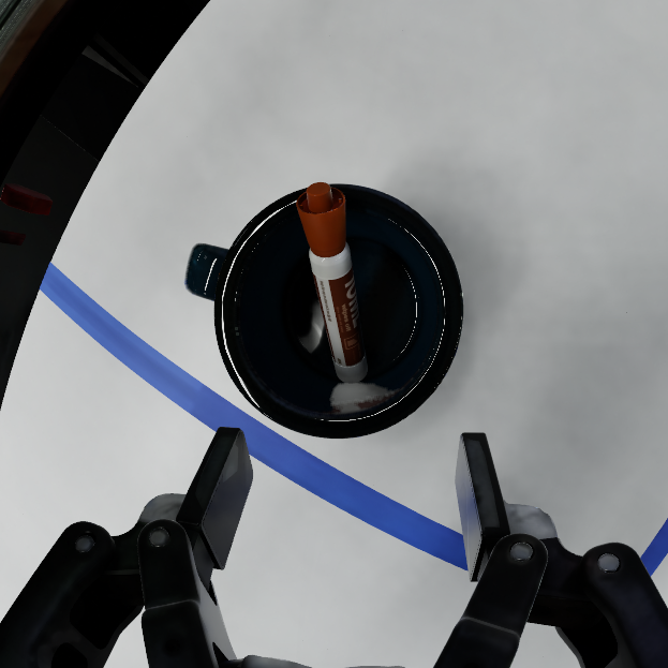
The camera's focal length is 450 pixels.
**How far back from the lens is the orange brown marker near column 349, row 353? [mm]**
226 mm

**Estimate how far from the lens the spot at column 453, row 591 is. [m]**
0.276 m

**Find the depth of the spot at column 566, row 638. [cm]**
7.9 cm

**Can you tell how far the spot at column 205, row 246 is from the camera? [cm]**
19.8 cm

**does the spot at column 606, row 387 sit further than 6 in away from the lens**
Yes

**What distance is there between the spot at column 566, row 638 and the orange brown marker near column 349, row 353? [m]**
0.166 m

